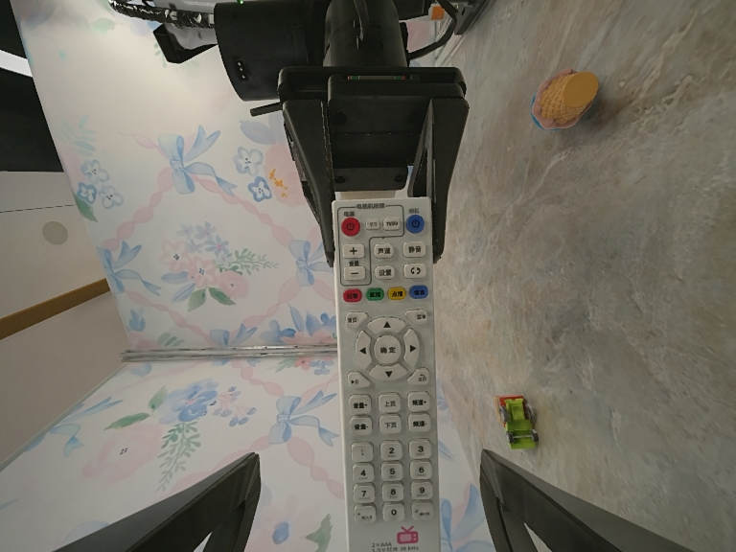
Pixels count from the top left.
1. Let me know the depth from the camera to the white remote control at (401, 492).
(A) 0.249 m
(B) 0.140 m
(B)
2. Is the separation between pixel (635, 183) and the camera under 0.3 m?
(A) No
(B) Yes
(B)
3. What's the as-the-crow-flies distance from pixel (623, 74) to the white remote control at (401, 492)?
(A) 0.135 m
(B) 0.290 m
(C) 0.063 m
(B)
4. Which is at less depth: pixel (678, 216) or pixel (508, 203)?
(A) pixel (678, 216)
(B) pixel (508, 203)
(A)
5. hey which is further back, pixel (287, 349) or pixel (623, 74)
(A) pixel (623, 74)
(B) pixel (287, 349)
(B)
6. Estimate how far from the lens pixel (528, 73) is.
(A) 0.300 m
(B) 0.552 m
(A)
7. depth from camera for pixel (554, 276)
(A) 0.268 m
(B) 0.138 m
(A)
